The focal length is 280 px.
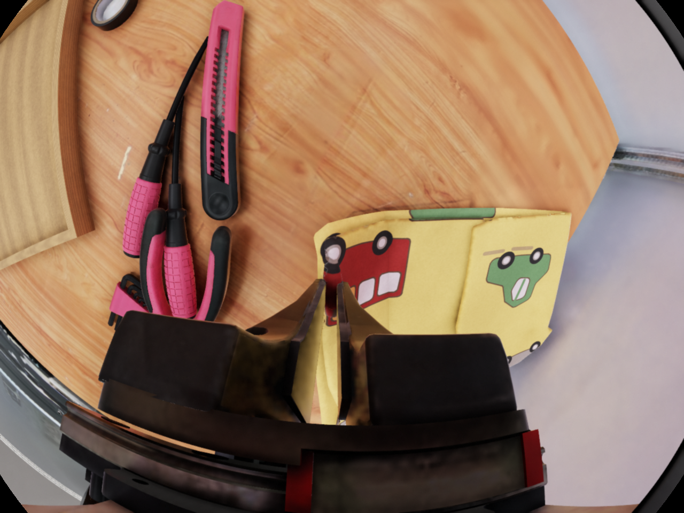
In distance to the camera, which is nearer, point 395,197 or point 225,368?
point 225,368

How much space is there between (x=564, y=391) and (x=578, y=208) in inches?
8.13

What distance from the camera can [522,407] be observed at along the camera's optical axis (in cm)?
24.3

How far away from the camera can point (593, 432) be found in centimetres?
15.5

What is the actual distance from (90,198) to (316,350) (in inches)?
8.32

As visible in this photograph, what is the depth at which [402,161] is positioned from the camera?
19.1cm

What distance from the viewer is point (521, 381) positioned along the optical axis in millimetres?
266

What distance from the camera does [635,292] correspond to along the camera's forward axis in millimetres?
190

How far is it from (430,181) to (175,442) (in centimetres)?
38.8

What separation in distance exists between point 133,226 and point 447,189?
0.755 feet

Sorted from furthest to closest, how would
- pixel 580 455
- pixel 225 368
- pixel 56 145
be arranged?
pixel 580 455
pixel 56 145
pixel 225 368

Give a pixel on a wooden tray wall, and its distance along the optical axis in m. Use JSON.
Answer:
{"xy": [74, 177], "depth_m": 0.137}

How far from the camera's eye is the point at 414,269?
210 mm

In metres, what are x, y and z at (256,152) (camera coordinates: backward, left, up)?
(-0.173, 0.058, 0.070)

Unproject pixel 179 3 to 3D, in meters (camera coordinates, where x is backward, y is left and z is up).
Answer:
(-0.122, 0.123, 0.191)

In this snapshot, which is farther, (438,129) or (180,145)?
(438,129)

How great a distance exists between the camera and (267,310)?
20.8 cm

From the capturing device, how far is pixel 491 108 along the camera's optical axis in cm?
18.8
